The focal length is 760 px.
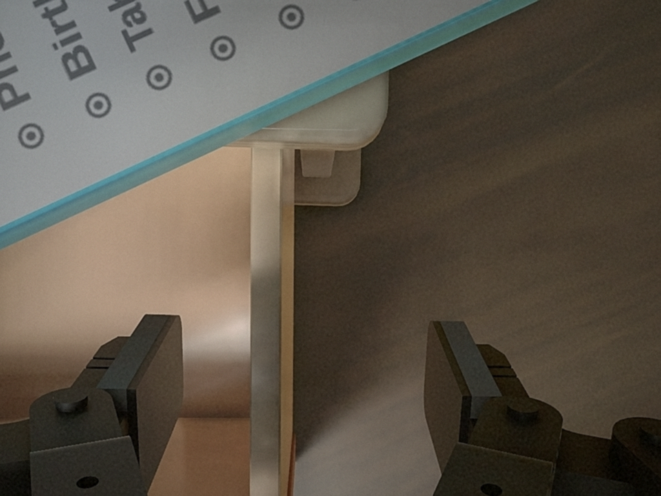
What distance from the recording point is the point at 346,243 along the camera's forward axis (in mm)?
236

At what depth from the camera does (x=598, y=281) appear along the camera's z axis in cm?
23.8

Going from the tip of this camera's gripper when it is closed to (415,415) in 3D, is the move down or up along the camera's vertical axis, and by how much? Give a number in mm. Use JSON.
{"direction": "down", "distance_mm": 27}

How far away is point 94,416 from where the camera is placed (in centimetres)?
11.2

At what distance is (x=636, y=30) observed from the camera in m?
0.242

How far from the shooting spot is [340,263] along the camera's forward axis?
0.236m

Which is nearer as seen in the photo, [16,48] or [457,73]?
[16,48]

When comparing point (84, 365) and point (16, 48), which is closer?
point (16, 48)

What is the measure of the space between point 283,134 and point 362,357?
12.3 cm

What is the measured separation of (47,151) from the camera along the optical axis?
110 mm

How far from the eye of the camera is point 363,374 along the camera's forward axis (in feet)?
0.769

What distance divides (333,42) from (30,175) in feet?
0.158

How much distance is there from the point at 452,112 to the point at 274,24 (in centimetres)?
13.6

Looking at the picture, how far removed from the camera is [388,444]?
0.767 ft

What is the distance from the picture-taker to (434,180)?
0.238m

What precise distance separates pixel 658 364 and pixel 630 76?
0.299 ft

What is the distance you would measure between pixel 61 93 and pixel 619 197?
7.20 inches

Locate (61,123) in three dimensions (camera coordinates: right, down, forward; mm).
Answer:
(-39, -18, 110)

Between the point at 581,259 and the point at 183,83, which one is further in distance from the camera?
the point at 581,259

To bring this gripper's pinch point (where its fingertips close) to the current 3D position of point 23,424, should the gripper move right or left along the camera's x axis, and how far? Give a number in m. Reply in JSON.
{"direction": "left", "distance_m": 0.042}

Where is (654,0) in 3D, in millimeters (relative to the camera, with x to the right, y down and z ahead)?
(103, -79, 242)

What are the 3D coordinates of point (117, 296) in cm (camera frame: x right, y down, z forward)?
(-6.3, 1.5, 22.6)

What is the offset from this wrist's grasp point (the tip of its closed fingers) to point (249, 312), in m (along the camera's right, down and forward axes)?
(-0.019, -0.005, 0.069)

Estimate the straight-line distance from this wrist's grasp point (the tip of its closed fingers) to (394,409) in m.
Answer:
0.084
